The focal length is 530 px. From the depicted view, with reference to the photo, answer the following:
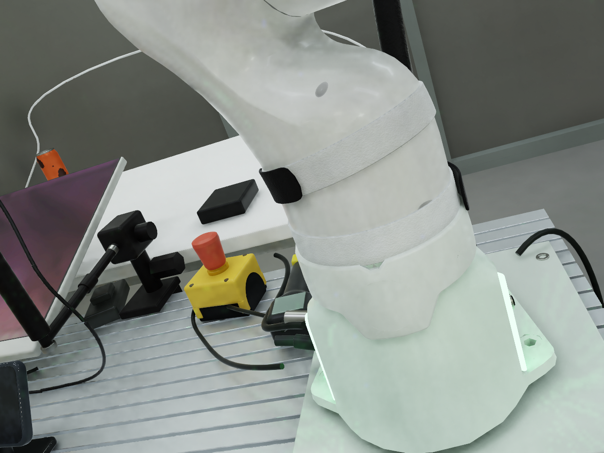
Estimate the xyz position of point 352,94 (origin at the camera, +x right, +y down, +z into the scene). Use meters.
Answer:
(0.027, -0.071, 0.286)

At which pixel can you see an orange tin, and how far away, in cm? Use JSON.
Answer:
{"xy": [45, 161], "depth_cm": 144.2}

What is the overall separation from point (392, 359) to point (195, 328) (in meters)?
0.366

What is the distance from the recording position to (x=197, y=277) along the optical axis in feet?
2.181

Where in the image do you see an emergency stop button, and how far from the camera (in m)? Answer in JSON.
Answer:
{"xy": [214, 287], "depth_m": 0.634}

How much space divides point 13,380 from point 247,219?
1.382 ft

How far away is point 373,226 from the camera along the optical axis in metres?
0.305

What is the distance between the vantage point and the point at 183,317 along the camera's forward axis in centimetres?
70.0

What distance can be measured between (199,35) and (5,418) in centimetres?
38.5

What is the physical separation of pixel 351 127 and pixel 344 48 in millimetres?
63

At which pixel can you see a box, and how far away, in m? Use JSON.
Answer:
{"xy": [240, 201], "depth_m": 0.844}

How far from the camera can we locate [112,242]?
72.3 centimetres

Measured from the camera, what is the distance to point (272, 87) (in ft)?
0.965

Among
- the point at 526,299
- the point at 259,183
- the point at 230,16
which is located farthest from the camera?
the point at 259,183

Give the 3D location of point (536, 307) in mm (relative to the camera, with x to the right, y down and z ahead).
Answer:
(202, 70, 460)

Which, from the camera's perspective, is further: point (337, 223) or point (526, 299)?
point (526, 299)

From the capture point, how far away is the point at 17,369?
0.467 m

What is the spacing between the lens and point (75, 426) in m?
0.560

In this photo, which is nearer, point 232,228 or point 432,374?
point 432,374

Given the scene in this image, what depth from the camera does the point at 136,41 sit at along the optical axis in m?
0.325
